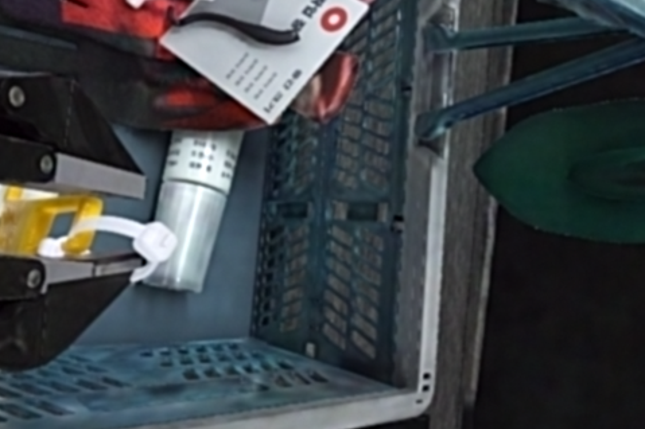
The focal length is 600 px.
For alignment with the green garden trowel located at (628, 178), what lateral step should the arm take? Write numbers in words.
Right by one hundred seventy millimetres

Based on the wrist camera, what up or down move of the end effector aligns it with the green garden trowel located at (628, 178)? Write numbers in words.
Up by twenty-six millimetres

How far must I push the gripper forward so the fingertips line up with the green garden trowel located at (628, 178)? Write numbers in words.
One hundred seventeen millimetres

